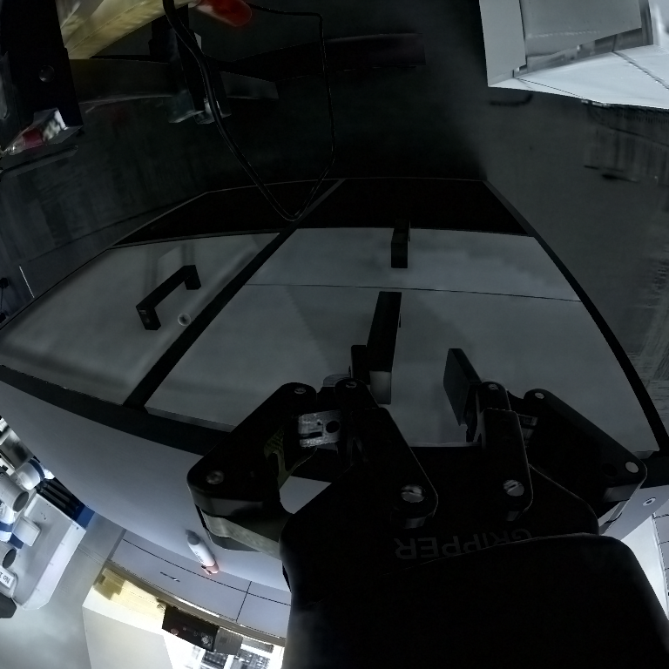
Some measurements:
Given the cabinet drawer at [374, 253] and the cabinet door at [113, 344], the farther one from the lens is the cabinet drawer.
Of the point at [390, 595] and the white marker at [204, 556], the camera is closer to the point at [390, 595].
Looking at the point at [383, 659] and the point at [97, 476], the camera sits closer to the point at [383, 659].
